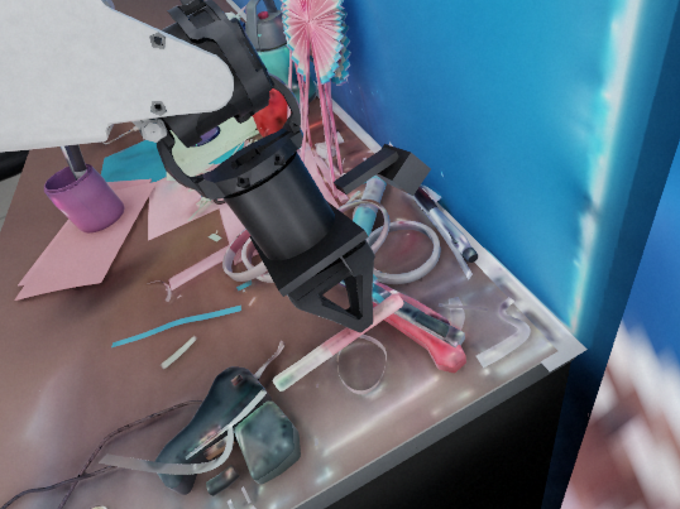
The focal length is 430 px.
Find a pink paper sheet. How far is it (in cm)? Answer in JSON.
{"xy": [89, 263], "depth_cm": 59.5}
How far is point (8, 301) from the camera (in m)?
0.583
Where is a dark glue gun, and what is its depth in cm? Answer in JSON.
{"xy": [267, 437], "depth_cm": 34.6}
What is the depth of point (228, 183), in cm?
25.5
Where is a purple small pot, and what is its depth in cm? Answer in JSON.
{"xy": [84, 203], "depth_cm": 60.9}
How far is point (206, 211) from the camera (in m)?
0.631
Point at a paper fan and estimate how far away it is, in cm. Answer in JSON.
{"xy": [320, 6], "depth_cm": 48.9}
